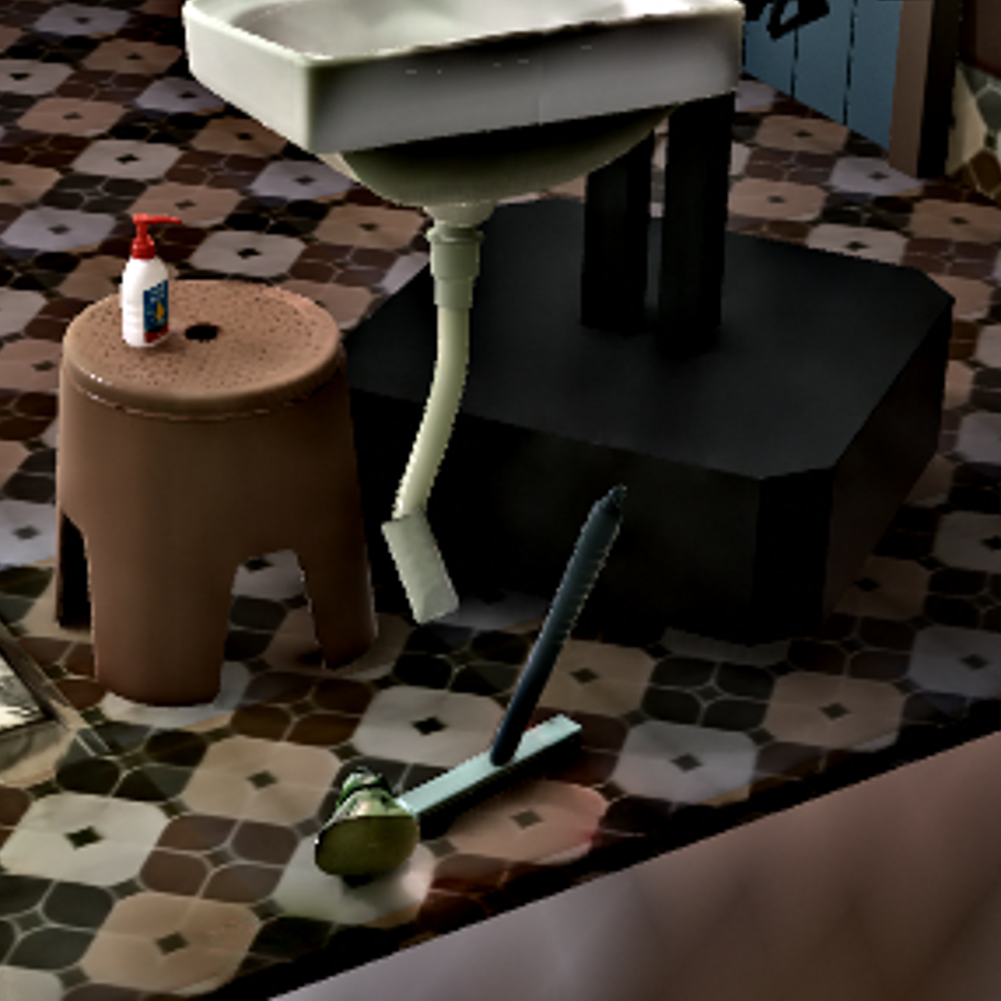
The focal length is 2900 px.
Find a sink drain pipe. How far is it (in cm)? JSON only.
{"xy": [446, 267], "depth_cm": 257.6}
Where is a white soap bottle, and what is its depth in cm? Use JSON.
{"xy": [152, 281], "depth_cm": 299.7}
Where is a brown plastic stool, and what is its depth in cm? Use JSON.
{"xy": [201, 467], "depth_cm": 296.7}
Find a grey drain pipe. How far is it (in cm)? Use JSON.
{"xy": [411, 544], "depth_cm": 258.7}
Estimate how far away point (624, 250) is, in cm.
330.7
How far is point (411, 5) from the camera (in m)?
2.63
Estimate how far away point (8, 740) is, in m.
2.96
